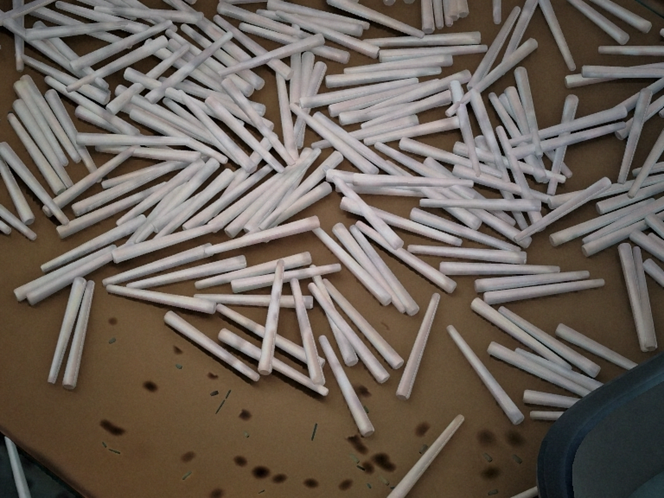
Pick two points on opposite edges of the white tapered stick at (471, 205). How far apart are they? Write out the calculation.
Real size ≈ 5.3 cm
Edge pixels: (420, 205), (541, 205)
Size in pixels = 541 − 420 = 121 px
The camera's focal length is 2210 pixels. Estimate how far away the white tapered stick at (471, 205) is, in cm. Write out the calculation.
Depth = focal length × real size ÷ size in pixels = 2210 × 5.3 ÷ 121 = 96.8 cm
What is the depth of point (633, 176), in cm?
98.9
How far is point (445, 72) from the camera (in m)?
1.016
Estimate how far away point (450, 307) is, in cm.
95.5
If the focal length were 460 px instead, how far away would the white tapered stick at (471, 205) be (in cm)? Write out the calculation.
Depth = focal length × real size ÷ size in pixels = 460 × 5.3 ÷ 121 = 20.1 cm
